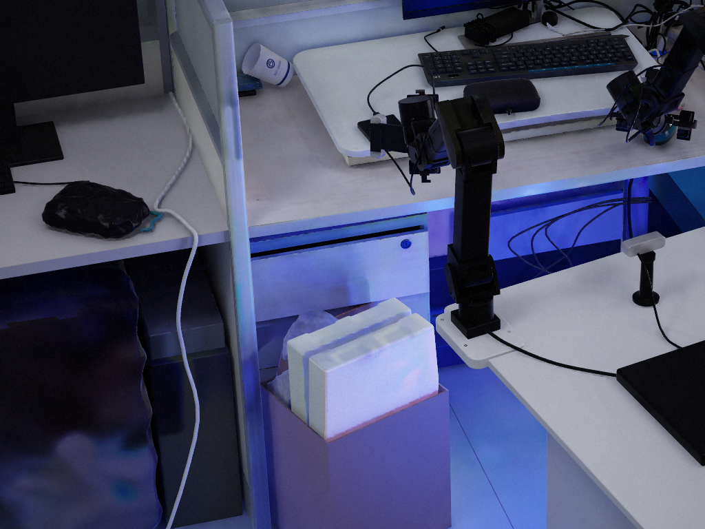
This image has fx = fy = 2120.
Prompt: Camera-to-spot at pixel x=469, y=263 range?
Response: 3.62 meters

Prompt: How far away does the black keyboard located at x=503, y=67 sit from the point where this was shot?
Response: 4.40 meters

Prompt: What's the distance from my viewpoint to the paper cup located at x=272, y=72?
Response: 4.49 meters

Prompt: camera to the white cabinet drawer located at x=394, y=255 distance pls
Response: 4.34 meters

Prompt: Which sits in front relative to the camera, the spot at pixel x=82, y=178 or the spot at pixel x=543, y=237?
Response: The spot at pixel x=82, y=178

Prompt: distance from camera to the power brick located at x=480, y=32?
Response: 4.52 meters

